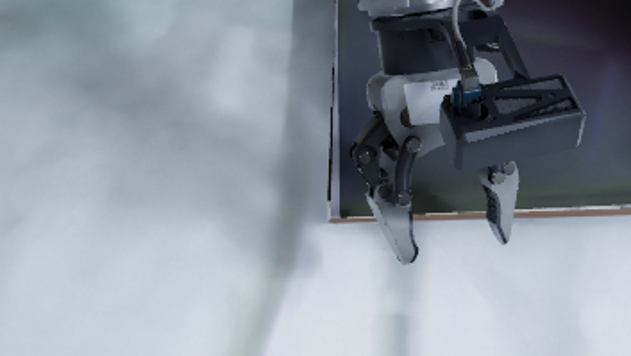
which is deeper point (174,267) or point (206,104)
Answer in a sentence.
Point (206,104) is deeper.
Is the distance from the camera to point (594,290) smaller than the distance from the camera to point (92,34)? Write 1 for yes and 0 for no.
1
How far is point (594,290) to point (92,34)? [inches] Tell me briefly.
Best guess: 21.2 inches.
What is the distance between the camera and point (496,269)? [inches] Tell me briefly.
25.4 inches, roughly.
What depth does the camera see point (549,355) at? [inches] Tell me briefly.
Close to 23.0 inches.
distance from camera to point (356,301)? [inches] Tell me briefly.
24.9 inches, roughly.
